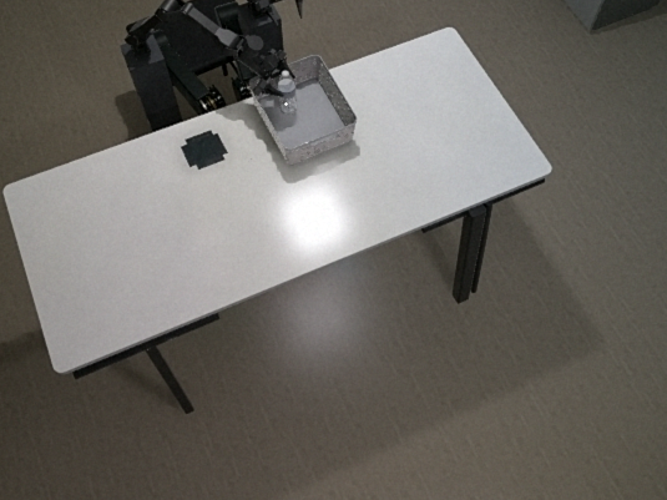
**Question:** depth of the clear water bottle at pixel (288, 91)
(in metres) Use a full sentence.
**Answer:** The distance between the camera and the clear water bottle at pixel (288, 91) comes out to 2.63 m.

**Question:** If I'm looking through this camera, how far away is the grey container at pixel (326, 124) (metres)? Use a full sentence.
**Answer:** The scene depth at the grey container at pixel (326, 124) is 2.74 m.

**Question:** Judging by depth only, is point (399, 399) nearer to the viewer than point (525, 21)? (Y/N)
**Answer:** Y

**Question:** For point (570, 242) and point (348, 8), which is farther from the camera? Use a full sentence.
**Answer:** Of point (570, 242) and point (348, 8), the one farther from the camera is point (348, 8).

**Question:** What distance separates point (142, 94) from the camera (metres)? Use a full sentence.
**Answer:** Point (142, 94) has a depth from the camera of 3.00 m.

**Question:** For this photo, is point (359, 327) or point (127, 289) closer to the camera? Use a full sentence.
**Answer:** Of point (359, 327) and point (127, 289), the shallower in depth is point (127, 289).

**Question:** What is the Euclidean distance between the clear water bottle at pixel (288, 91) and the grey container at pixel (326, 124) (metres)? Use a full sentence.
**Answer:** The straight-line distance between the clear water bottle at pixel (288, 91) and the grey container at pixel (326, 124) is 0.20 m.

